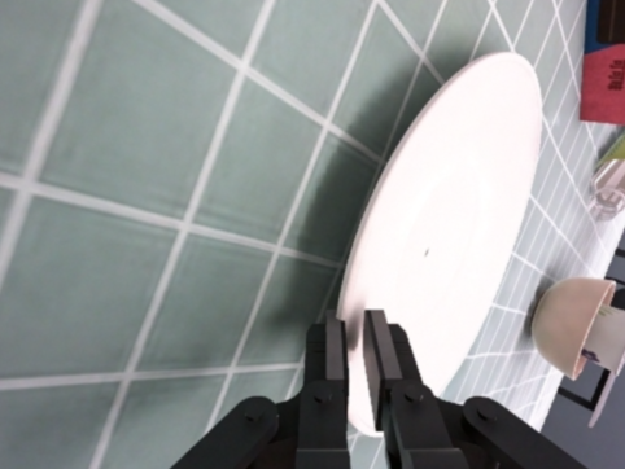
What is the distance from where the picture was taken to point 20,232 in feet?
0.289

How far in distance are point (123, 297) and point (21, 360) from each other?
2.6 cm

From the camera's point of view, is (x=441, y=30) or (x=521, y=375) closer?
(x=441, y=30)

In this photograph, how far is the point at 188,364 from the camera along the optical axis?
0.132 meters

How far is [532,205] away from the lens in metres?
0.339

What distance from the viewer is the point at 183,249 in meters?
0.117

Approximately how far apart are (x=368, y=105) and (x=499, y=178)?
13.5 centimetres

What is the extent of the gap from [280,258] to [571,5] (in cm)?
27.0

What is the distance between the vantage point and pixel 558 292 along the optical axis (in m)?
0.433

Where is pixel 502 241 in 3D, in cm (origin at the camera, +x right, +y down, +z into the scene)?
(13.4, 0.5, 28.4)

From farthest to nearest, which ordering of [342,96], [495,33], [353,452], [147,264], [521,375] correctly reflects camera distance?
[521,375] > [353,452] > [495,33] > [342,96] > [147,264]

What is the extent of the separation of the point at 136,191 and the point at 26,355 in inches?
1.83

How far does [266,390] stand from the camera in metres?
0.164

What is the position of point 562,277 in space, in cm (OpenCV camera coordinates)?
(31.9, 5.5, 51.6)

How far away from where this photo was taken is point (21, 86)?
0.264 feet

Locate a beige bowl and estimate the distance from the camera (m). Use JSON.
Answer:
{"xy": [582, 297], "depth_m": 0.411}

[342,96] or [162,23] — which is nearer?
[162,23]

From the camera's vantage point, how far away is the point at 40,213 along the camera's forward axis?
0.294ft
